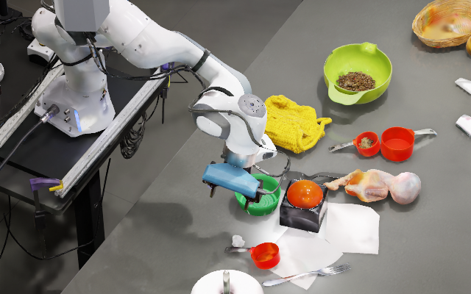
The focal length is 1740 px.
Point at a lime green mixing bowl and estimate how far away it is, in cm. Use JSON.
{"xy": [363, 57], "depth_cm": 480.0}
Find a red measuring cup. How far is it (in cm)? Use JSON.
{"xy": [393, 142], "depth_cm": 463.7}
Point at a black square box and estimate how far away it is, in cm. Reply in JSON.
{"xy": [297, 207], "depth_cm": 437.4}
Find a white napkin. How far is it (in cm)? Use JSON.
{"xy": [308, 251], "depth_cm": 437.7}
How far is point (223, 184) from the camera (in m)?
4.174
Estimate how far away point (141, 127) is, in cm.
492.9
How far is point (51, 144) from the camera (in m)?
4.744
